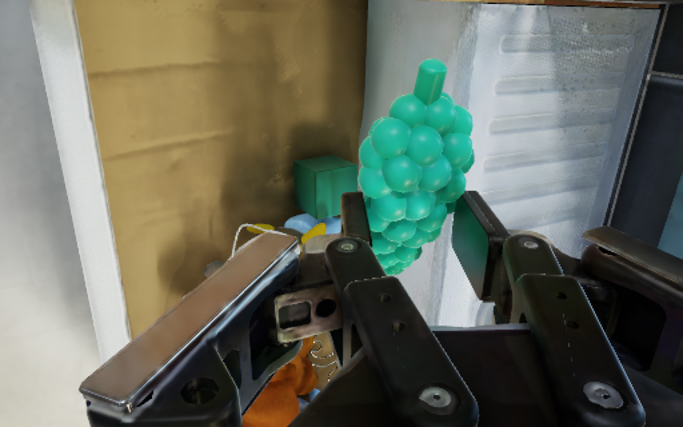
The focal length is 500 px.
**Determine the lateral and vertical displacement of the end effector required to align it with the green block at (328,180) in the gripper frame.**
26 millimeters to the left, then 32 millimeters down

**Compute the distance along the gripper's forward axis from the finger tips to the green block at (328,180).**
113 millimeters

